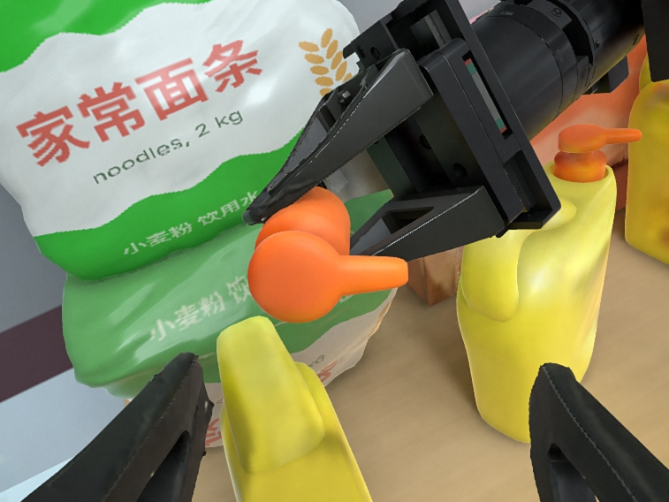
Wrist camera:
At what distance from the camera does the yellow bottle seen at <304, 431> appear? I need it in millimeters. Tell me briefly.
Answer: About 235 millimetres from the camera.
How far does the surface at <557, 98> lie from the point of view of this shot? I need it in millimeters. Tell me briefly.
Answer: Depth: 208 millimetres.
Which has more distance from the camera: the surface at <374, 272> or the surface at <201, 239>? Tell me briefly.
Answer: Farther: the surface at <201, 239>
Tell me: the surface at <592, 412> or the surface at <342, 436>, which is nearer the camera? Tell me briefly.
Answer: The surface at <592, 412> sits closer.
